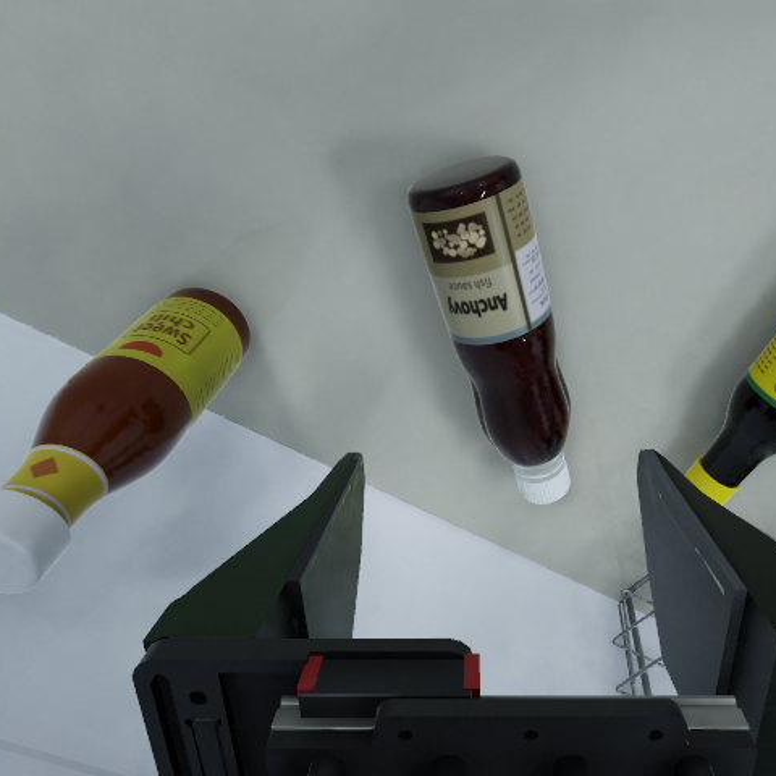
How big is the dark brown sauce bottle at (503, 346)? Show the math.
Physical size ≈ 16.3 cm
Opposite edges: (458, 163), (535, 473)
Size in the image = √((535 − 458)² + (473 − 163)²) = 319 px
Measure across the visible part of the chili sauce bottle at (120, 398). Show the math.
Physical size ≈ 5.0 cm
Opposite edges: (85, 363), (172, 450)
Size in the image = √((172 − 85)² + (450 − 363)²) = 123 px
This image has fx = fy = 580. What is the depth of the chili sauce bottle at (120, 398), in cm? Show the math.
Depth = focal length × physical size ÷ size in the image = 580 × 5.0 ÷ 123 = 23.6 cm
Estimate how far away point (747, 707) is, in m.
0.12
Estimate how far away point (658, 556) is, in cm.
16.4
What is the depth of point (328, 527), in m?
0.14
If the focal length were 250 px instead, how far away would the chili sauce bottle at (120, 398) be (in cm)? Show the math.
Depth = focal length × physical size ÷ size in the image = 250 × 5.0 ÷ 123 = 10.2 cm
